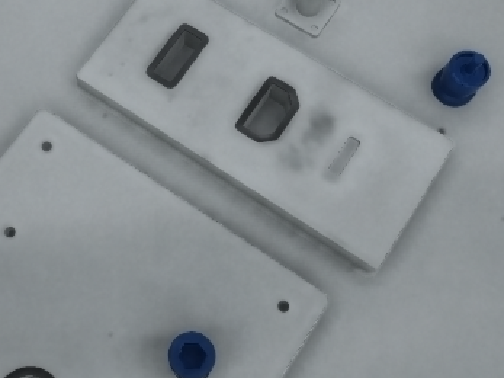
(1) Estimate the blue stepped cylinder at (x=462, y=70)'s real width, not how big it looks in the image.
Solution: 14 mm
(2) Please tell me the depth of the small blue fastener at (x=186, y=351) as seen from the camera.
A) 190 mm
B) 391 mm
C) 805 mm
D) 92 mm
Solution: A
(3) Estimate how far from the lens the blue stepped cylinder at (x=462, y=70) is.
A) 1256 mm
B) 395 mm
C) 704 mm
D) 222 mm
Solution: D
